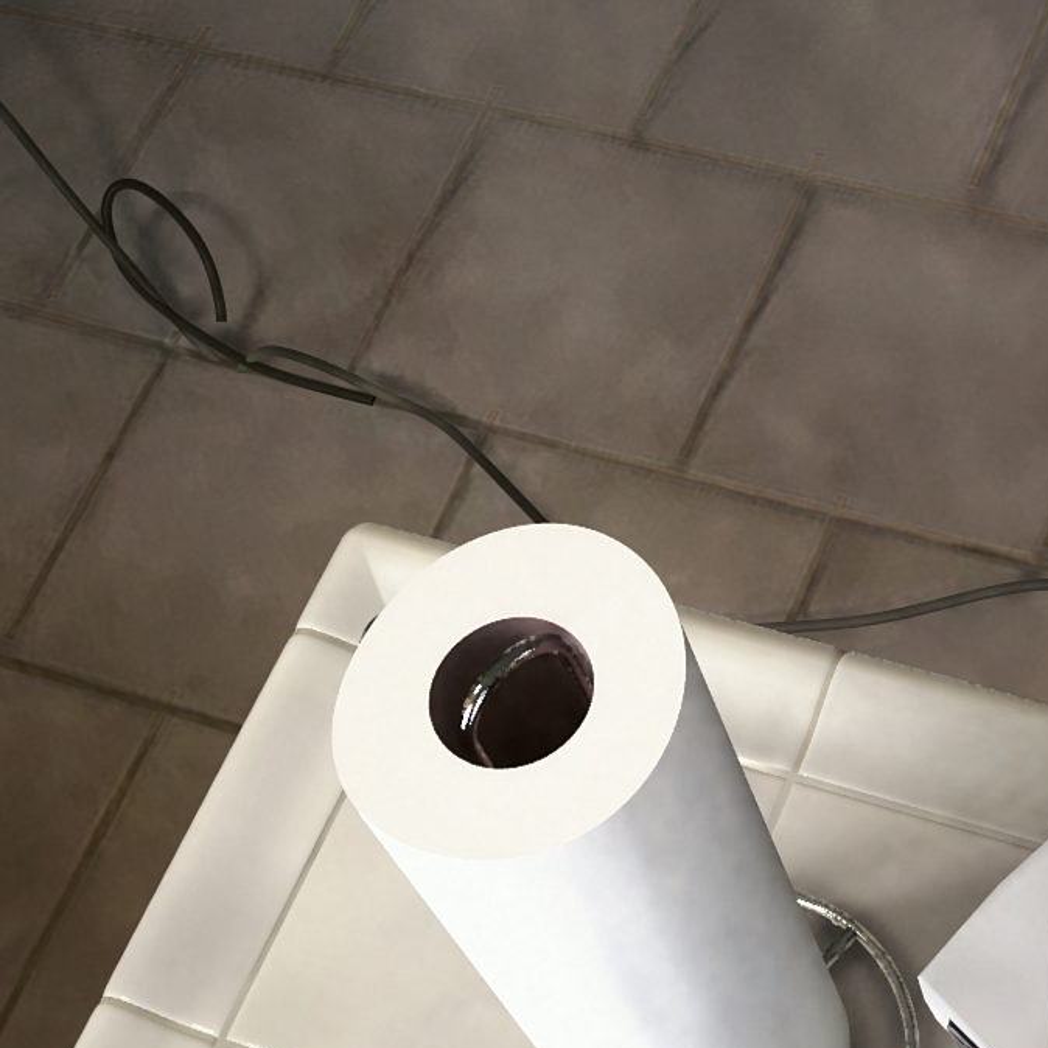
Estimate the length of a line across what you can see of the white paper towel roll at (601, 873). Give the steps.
Actual span ~ 8.8 cm
Opposite edges: (477, 967), (742, 768)
Span in the image = sqrt((742 - 477)**2 + (967 - 768)**2) = 331 px
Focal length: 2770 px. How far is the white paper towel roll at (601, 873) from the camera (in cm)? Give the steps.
Depth = focal length * actual span / span in the image = 2770 * 8.8 / 331 = 73.6 cm
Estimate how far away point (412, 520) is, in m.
2.192
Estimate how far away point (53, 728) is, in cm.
215.4
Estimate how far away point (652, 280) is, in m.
2.267
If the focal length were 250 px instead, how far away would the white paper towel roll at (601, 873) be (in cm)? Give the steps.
Depth = focal length * actual span / span in the image = 250 * 8.8 / 331 = 6.6 cm
